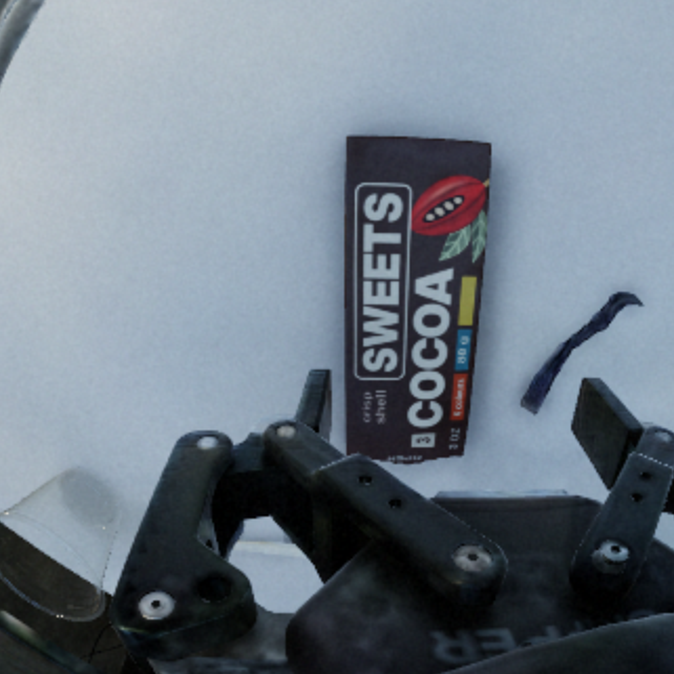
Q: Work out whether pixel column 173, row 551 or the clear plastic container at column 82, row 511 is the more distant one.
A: The clear plastic container at column 82, row 511
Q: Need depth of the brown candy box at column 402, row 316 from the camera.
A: Around 8.7 inches
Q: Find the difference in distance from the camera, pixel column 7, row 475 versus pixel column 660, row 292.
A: Around 2.9 inches
